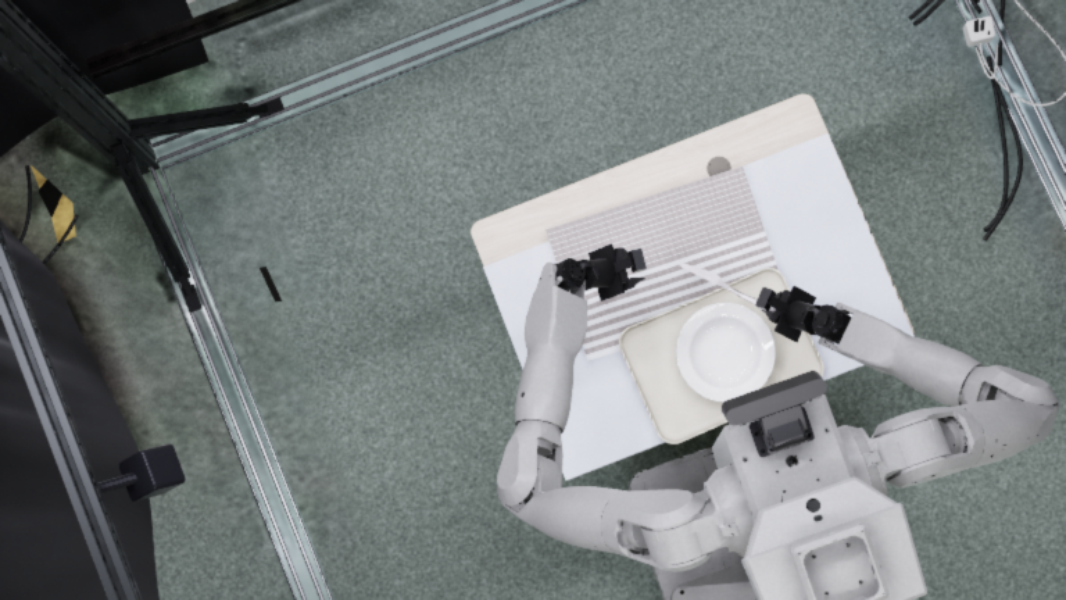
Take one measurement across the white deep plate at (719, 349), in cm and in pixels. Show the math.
Physical size ≈ 20.9 cm
Opposite edges: (678, 367), (771, 333)
Size in pixels = √((771 − 678)² + (367 − 333)²) = 99 px
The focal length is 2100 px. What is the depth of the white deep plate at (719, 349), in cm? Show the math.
Depth = focal length × physical size / size in pixels = 2100 × 20.9 / 99 = 443.3 cm
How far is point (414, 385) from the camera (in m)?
5.190
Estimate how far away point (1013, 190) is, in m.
5.190
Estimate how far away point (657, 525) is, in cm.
361.3
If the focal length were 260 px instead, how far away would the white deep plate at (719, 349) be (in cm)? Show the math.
Depth = focal length × physical size / size in pixels = 260 × 20.9 / 99 = 54.9 cm
